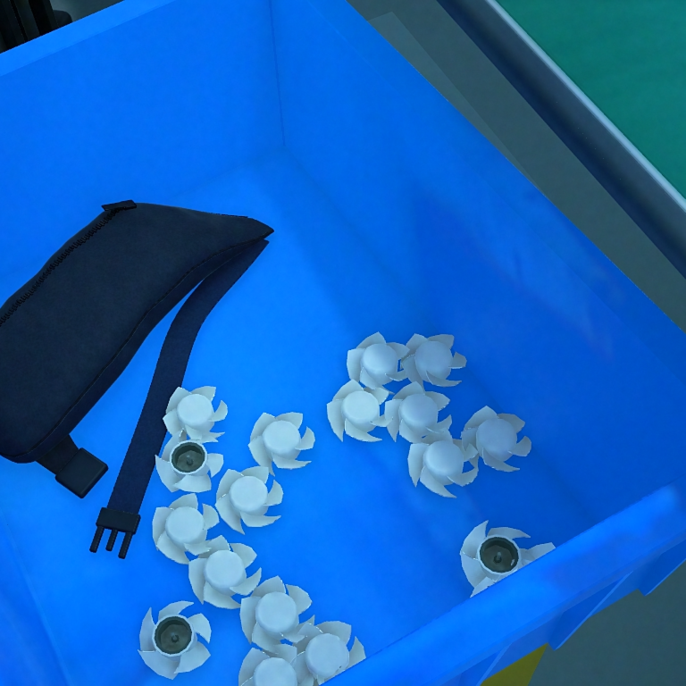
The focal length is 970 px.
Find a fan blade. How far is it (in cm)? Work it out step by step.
Pixel: (179, 639)
Edge pixels: (140, 654), (207, 620)
Size in pixels = √((207 - 140)² + (654 - 620)²) = 75 px
Physical size ≈ 4.4 cm
Distance from the camera = focal length · physical size / size in pixels = 970 · 4.4 / 75 = 56.9 cm
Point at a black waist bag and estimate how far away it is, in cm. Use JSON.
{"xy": [1, 370], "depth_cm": 64.3}
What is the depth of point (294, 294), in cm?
71.3
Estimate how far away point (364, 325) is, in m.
0.690
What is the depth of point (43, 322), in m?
0.655
